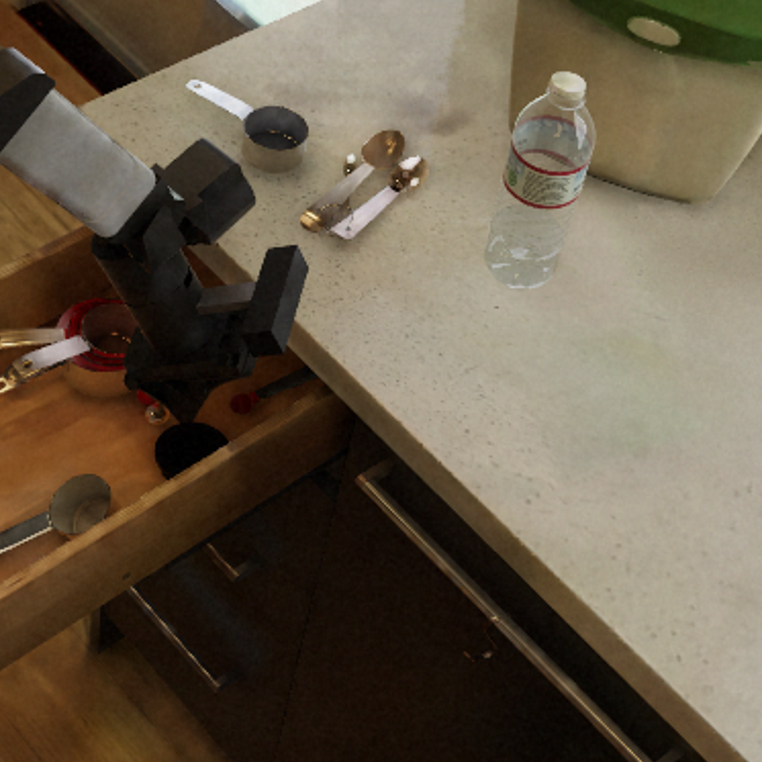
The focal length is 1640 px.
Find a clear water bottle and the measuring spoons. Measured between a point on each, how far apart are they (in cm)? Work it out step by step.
Clear water bottle: at (550, 193), depth ~ 127.3 cm
Measuring spoons: at (376, 156), depth ~ 143.3 cm
Offset in the image plane ~ 14.6 cm
Depth offset = 143.3 - 127.3 = 16.0 cm
Total distance = sqrt(offset in the image plane**2 + depth offset**2) = sqrt(14.6**2 + 16.0**2) = 21.7 cm
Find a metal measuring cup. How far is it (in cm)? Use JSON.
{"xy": [276, 146], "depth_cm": 142.2}
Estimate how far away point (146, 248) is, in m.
1.128
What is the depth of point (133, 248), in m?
1.131
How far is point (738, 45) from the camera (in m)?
1.285
